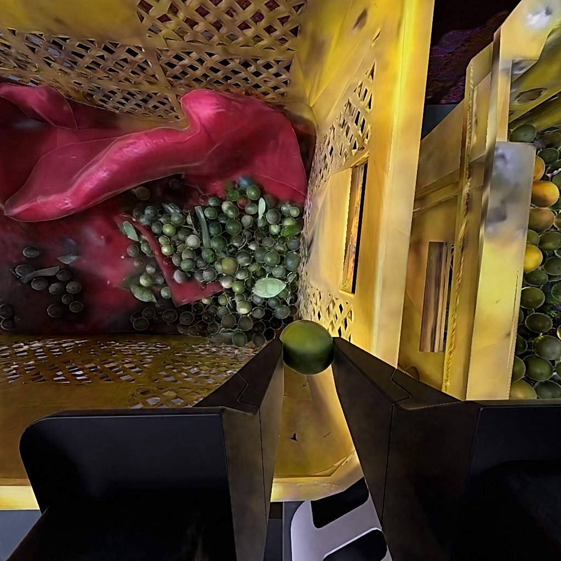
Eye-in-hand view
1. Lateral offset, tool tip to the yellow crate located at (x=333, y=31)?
Right: 3.2 centimetres
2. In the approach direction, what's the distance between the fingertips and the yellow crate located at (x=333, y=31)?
16.2 centimetres
